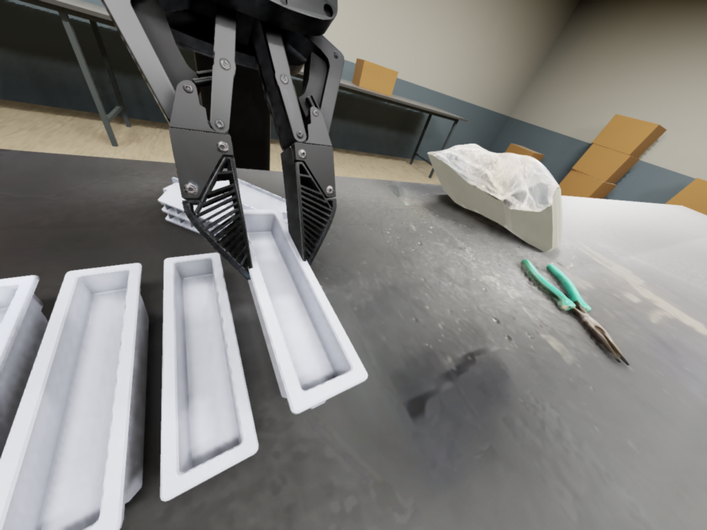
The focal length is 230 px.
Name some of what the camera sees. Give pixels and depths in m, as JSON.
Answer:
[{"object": "plastic-wrapped block", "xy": [487, 183], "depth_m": 0.411}, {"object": "green handled pliers", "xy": [576, 309], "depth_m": 0.301}]

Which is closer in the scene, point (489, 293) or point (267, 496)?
point (267, 496)

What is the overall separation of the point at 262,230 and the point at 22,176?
0.294m

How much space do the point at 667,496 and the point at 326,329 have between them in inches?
11.05

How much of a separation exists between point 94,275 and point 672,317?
72.3 centimetres

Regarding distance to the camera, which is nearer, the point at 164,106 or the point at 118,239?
the point at 164,106

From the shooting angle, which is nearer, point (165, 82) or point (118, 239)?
point (165, 82)

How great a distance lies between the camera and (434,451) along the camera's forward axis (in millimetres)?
149

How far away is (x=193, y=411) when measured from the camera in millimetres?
116

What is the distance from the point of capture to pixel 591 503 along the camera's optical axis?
0.492 ft

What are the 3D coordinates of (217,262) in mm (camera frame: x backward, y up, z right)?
(-170, 2, -101)

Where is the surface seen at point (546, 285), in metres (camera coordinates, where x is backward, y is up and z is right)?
(-0.324, -0.029, 0.274)

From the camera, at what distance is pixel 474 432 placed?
0.165 metres

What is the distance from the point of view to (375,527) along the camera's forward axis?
11.8 cm

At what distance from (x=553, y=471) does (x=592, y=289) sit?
1.157 ft

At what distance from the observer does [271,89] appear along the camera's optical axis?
0.422ft

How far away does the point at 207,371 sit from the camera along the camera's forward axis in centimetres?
13.1

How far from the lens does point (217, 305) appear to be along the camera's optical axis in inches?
6.38
